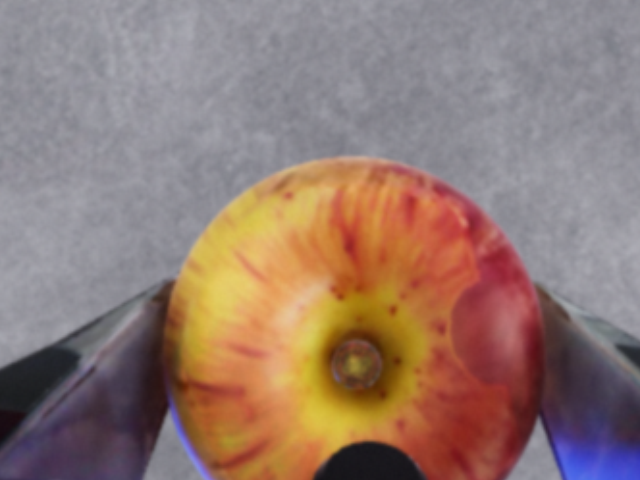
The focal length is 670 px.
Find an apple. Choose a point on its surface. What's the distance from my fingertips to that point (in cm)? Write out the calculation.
Where the fingertips would meet: pixel (354, 301), depth ≈ 14.0 cm
Apple: pixel (388, 303), depth ≈ 11.1 cm
Ahead = object depth − fingertip depth = 11.1 − 14.0 = -2.9 cm
Right of the fingertips ≈ 0.5 cm
Down from the fingertips ≈ -0.3 cm
Straight-line distance = √(ahead² + right² + down²) = √((-2.9)² + 0.5² + (-0.3)²) = 3.0 cm
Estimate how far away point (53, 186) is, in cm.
23.9
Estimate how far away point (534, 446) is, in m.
0.237
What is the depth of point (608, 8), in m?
0.240
